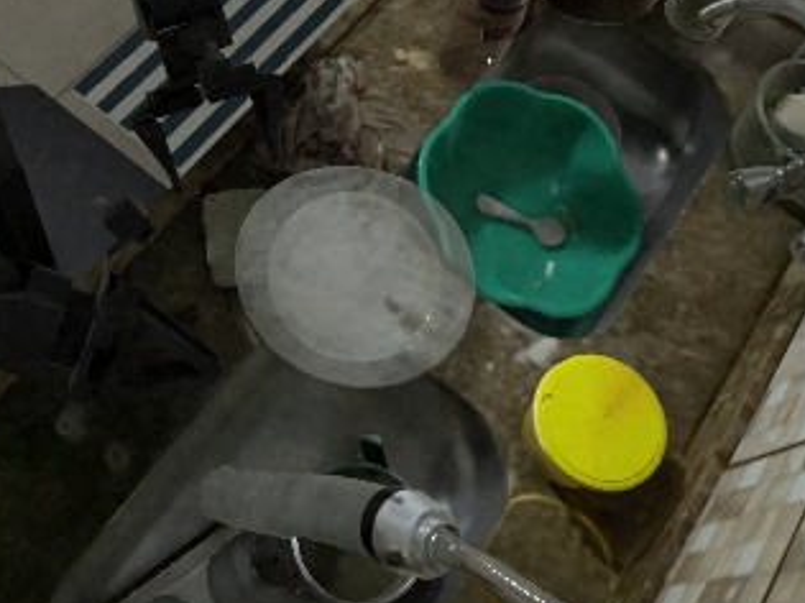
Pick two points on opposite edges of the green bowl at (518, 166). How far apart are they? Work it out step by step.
True size ≈ 27.5 cm
Edges: (474, 87), (596, 308)
Size in pixels = √((596 − 474)² + (308 − 87)²) = 252 px
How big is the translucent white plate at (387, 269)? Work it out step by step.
True size ≈ 23.0 cm
Edges: (235, 277), (474, 277)
Size in pixels = 474 − 235 = 239 px
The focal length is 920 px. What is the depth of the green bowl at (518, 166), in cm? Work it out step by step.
Depth = focal length × true size / size in pixels = 920 × 27.5 / 252 = 100.4 cm
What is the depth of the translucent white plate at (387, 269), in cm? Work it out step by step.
Depth = focal length × true size / size in pixels = 920 × 23.0 / 239 = 88.5 cm
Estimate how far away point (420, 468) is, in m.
0.966
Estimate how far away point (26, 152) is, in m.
1.642
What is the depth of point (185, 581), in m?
0.866
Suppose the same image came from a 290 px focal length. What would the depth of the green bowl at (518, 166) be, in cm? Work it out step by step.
Depth = focal length × true size / size in pixels = 290 × 27.5 / 252 = 31.6 cm
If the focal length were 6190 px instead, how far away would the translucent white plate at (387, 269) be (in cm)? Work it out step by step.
Depth = focal length × true size / size in pixels = 6190 × 23.0 / 239 = 595.7 cm
